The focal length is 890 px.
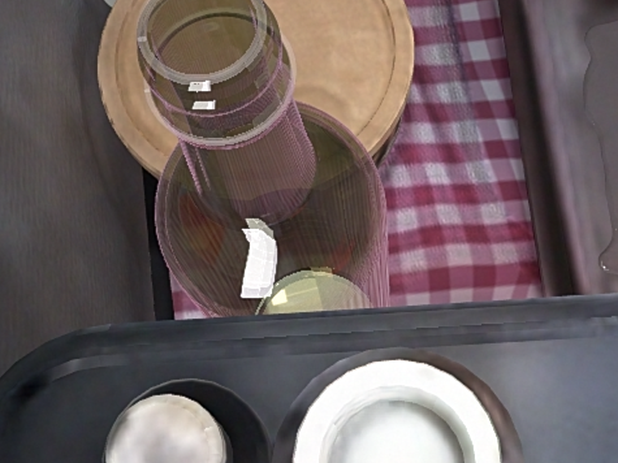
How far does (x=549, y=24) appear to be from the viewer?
477 millimetres

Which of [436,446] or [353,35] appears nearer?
[436,446]

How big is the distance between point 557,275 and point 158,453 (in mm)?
316

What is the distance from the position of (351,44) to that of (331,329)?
27.4 centimetres

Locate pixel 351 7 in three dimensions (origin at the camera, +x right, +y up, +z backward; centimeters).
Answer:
(2.2, 11.1, -45.0)

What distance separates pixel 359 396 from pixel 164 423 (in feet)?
0.110

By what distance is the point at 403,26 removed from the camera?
1.446 ft

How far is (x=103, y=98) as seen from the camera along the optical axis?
0.443 m

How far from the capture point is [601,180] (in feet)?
1.461

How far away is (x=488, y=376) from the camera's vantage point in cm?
18.2

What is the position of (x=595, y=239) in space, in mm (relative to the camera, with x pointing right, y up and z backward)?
(142, -4, -435)

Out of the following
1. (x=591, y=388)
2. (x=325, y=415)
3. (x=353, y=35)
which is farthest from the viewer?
(x=353, y=35)

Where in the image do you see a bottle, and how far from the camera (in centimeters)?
(297,200), 24.1 centimeters

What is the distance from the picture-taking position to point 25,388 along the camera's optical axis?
19.0 centimetres

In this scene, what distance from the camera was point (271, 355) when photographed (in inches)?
7.41

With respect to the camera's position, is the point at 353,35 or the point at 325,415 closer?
the point at 325,415

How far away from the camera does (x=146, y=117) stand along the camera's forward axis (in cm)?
43.9

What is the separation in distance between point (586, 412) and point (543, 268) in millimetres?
259
